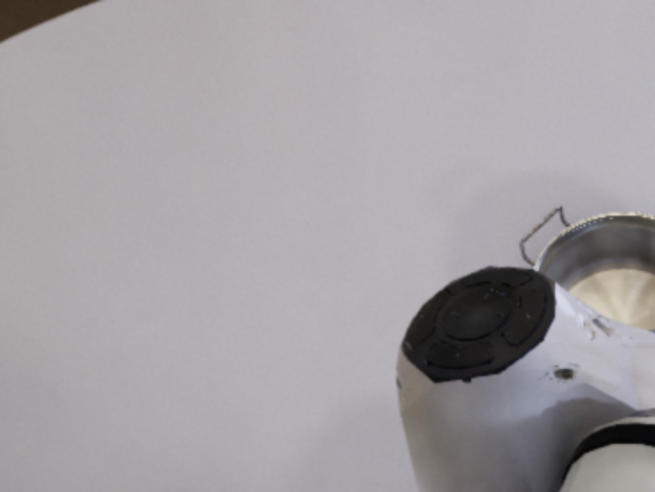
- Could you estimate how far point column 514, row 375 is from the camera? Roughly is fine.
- In camera coordinates, point column 514, row 375 has a depth of 1.8 metres.
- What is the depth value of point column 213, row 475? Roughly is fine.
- From where the picture was taken, point column 213, row 475 is about 2.3 metres away.
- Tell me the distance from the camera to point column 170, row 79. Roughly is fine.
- The distance from the camera to point column 170, row 79 comes out to 2.4 metres.
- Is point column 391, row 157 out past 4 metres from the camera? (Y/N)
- N
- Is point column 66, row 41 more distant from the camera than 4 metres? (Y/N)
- N
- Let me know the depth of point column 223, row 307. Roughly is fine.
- The distance from the camera to point column 223, row 307 is 2.3 metres.
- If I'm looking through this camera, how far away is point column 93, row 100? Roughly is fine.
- The camera sees point column 93, row 100 at a depth of 2.4 metres.
